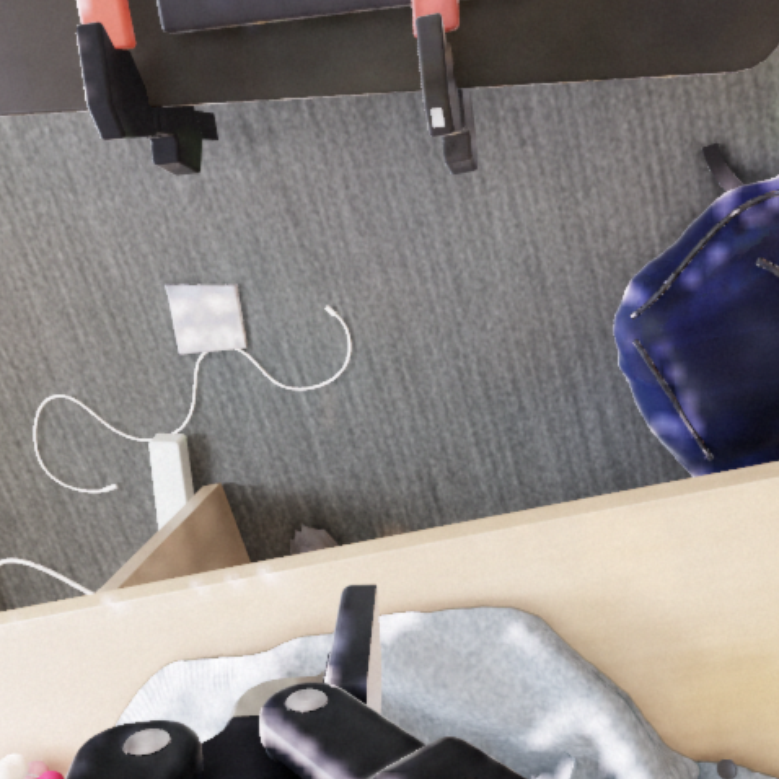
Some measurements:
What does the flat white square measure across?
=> 0.4 feet
